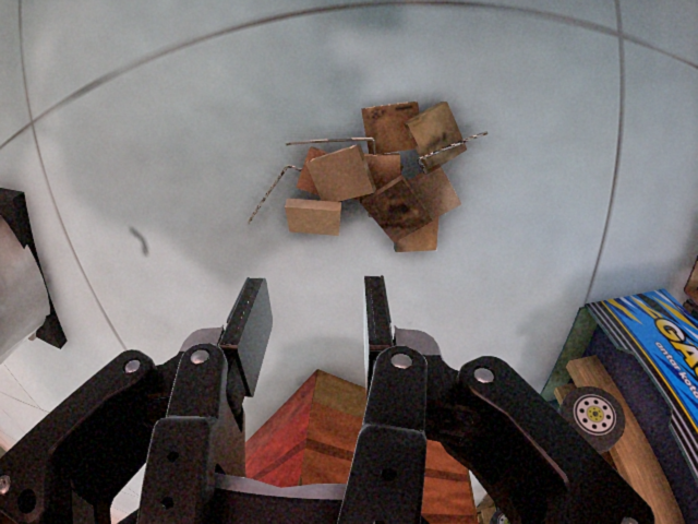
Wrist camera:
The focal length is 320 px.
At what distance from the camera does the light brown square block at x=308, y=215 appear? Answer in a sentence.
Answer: The picture puts the light brown square block at x=308, y=215 at a depth of 6 inches.
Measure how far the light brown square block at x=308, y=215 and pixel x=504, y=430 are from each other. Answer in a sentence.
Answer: The real-world distance between the light brown square block at x=308, y=215 and pixel x=504, y=430 is approximately 5 inches.
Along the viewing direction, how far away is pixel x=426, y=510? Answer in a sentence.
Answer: Judging by eye, pixel x=426, y=510 is 7 inches from the camera.
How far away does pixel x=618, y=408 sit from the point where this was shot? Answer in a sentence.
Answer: Pixel x=618, y=408 is at a depth of 6 inches.
